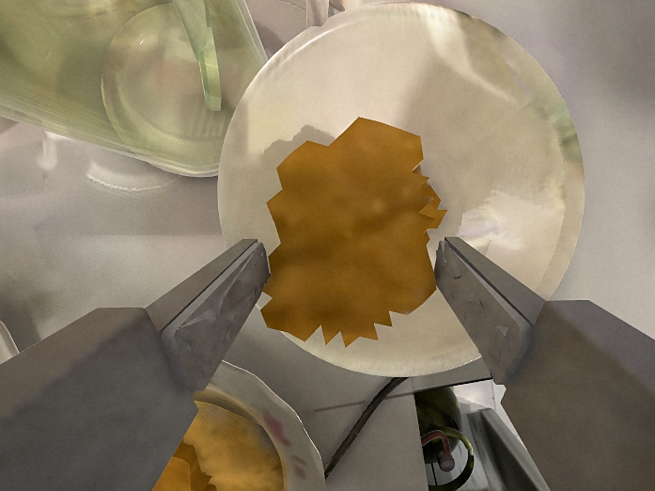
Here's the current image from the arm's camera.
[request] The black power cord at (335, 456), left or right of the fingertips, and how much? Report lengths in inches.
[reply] 0.6 in left
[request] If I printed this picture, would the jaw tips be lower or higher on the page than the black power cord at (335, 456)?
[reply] higher
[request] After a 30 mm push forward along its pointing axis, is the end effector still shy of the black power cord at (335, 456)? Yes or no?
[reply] no
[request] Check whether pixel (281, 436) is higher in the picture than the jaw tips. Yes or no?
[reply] no
